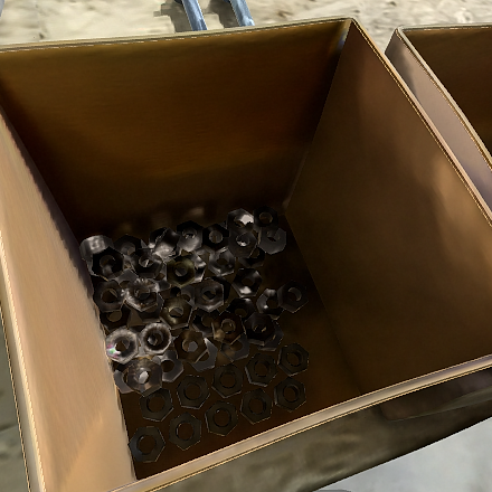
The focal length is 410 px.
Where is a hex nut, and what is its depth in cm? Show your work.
Pixel: (186, 319)
Edges: (163, 300), (187, 324)
Size in pixels = √((187 - 163)² + (324 - 300)²) = 34 px
Real size ≈ 1.5 cm
Depth = focal length · real size / size in pixels = 410 · 1.5 / 34 = 18.1 cm
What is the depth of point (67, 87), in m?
0.115
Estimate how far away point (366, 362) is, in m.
0.174
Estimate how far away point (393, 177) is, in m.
0.127
